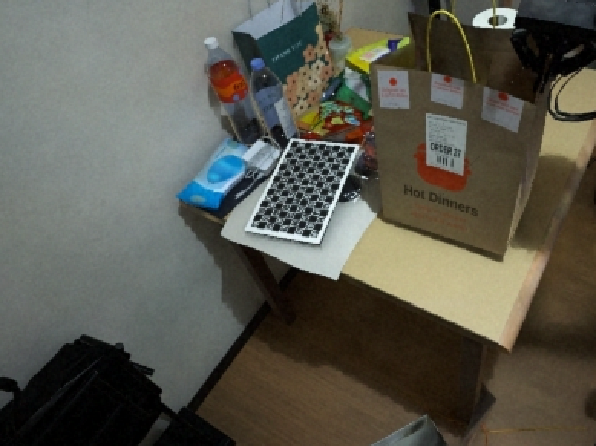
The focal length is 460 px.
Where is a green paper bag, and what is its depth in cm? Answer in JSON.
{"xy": [293, 31], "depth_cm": 121.9}
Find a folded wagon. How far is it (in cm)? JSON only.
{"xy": [80, 425], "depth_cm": 98.3}
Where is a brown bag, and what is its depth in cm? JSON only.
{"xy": [429, 138], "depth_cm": 84.0}
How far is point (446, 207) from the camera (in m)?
0.94
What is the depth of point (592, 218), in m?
1.90
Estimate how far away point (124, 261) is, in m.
1.18
